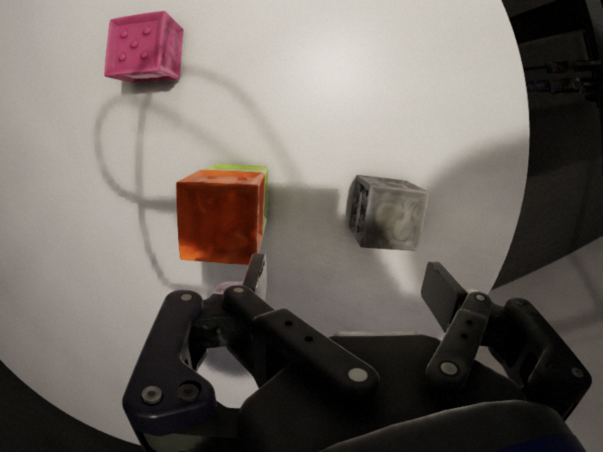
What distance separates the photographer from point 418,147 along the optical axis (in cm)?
28.9

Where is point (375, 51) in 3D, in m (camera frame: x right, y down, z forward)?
(0.070, -0.165, 0.259)

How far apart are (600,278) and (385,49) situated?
4.858 feet

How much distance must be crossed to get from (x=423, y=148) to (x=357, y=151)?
0.224ft

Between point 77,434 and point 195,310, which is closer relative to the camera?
point 195,310

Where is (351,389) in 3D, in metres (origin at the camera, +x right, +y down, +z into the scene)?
(0.012, 0.038, 0.066)

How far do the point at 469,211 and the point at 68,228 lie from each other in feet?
1.520

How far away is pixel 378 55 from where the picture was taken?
0.853 ft

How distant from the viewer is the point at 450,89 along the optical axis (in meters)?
0.271

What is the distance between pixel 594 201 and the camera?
110.9 cm

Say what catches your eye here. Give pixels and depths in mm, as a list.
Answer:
- orange toy block (215,218): 195 mm
- grey toy block (388,214): 253 mm
- pink toy block (129,42): 203 mm

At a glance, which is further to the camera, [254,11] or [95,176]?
[95,176]

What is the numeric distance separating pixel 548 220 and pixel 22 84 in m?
1.723

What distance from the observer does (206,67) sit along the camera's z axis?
10.18 inches

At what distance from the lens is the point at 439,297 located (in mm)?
140

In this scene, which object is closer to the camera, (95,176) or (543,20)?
(95,176)

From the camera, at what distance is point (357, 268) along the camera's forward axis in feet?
1.074

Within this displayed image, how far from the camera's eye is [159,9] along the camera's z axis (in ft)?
0.773
